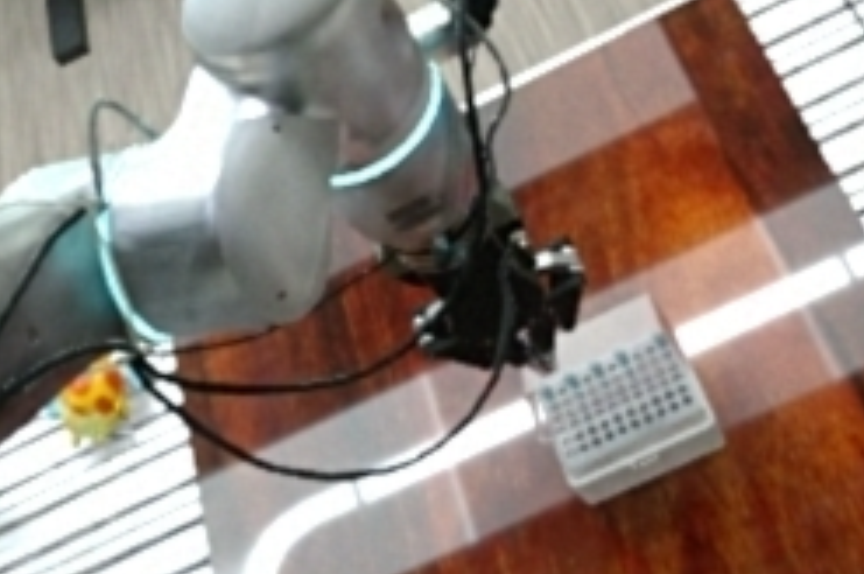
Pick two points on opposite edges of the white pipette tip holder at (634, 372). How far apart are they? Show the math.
Actual size ≈ 12.2 cm
Opposite edges: (538, 435), (692, 365)
Size in pixels = √((692 − 538)² + (435 − 365)²) = 169 px
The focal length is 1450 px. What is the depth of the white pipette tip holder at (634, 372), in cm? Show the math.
Depth = focal length × actual size / size in pixels = 1450 × 12.2 / 169 = 104.7 cm
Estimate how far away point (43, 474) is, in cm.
136.8
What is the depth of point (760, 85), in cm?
127.1
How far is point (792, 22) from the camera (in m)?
1.296
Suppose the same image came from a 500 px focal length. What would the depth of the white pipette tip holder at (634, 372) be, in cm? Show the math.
Depth = focal length × actual size / size in pixels = 500 × 12.2 / 169 = 36.1 cm
